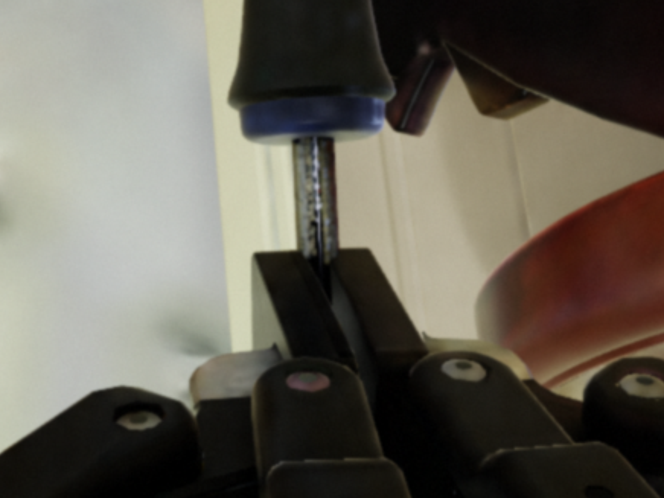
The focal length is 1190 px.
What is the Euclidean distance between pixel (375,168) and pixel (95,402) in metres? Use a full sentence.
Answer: A straight line from pixel (375,168) to pixel (95,402) would be 0.542 m long.
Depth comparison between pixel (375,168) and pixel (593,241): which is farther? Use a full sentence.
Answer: Given pixel (375,168) and pixel (593,241), the farther one from the lens is pixel (375,168).
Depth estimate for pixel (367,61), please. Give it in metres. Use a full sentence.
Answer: Looking through the camera, pixel (367,61) is about 0.161 m away.
